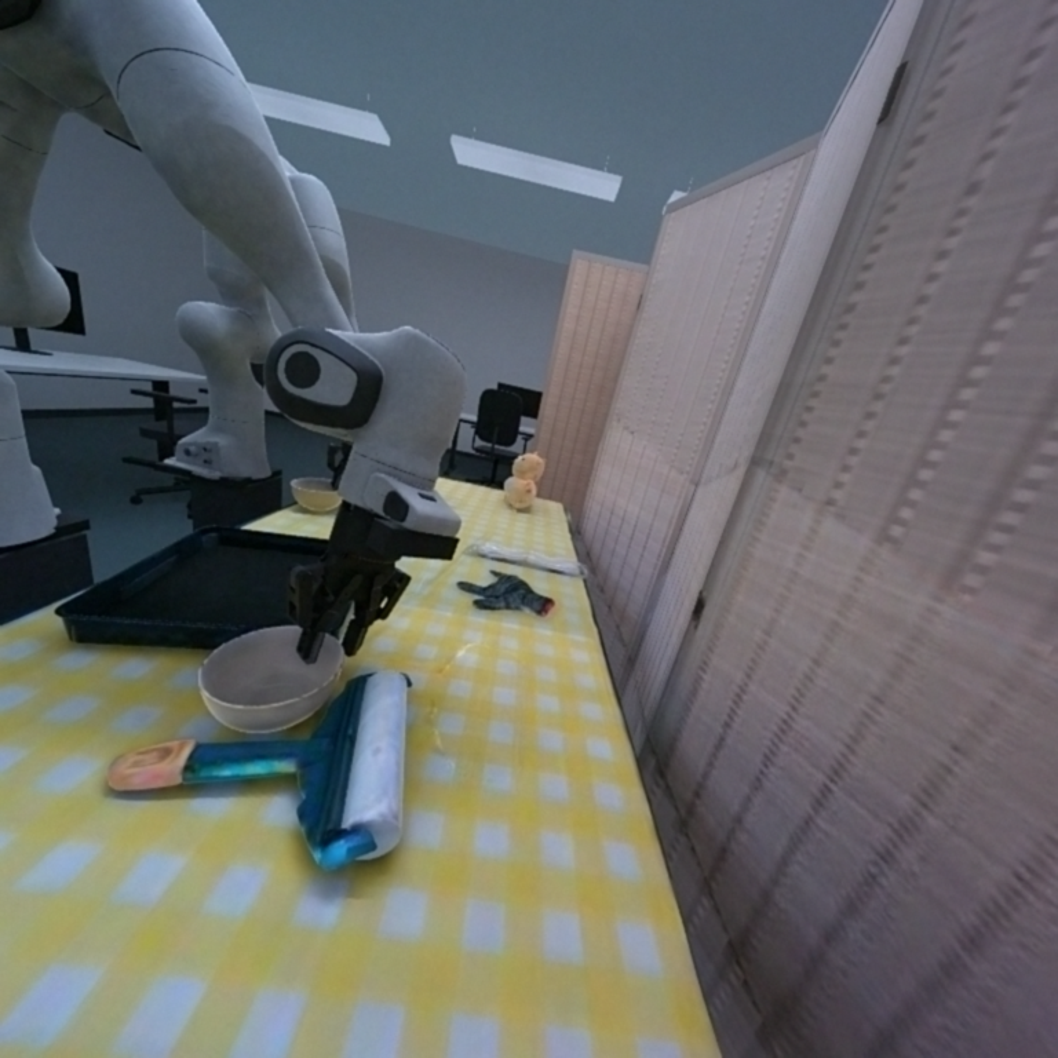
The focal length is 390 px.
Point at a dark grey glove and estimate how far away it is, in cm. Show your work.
Position in the image: (517, 594)
Edges: (457, 586), (548, 597)
Apparent size = √((548 - 457)² + (597 - 586)²) = 92 px
Physical size ≈ 16.7 cm
Depth = focal length · physical size / apparent size = 390 · 16.7 / 92 = 70.8 cm
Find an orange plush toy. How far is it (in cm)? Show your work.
Position in the image: (521, 471)
Edges: (513, 508), (531, 454)
Apparent size = √((531 - 513)² + (508 - 454)²) = 57 px
Physical size ≈ 18.6 cm
Depth = focal length · physical size / apparent size = 390 · 18.6 / 57 = 127.3 cm
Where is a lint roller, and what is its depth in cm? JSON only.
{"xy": [197, 761], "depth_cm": 30.4}
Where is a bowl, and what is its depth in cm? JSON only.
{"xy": [243, 667], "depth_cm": 39.7}
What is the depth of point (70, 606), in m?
0.417
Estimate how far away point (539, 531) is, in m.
1.119
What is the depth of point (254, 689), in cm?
39.7
